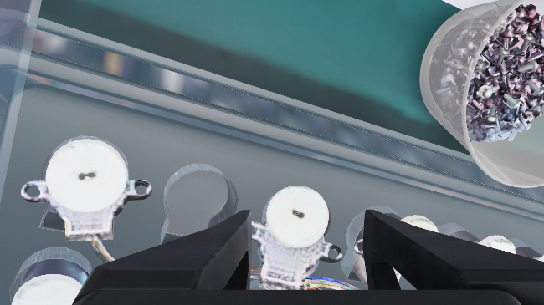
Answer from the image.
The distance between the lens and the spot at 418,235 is 11.1 centimetres.
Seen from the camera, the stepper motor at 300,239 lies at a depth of 17.2 centimetres.
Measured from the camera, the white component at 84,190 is 14.7 centimetres away.
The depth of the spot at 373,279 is 14.2 centimetres.
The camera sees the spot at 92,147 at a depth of 14.4 centimetres.
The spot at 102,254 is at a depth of 16.9 centimetres.
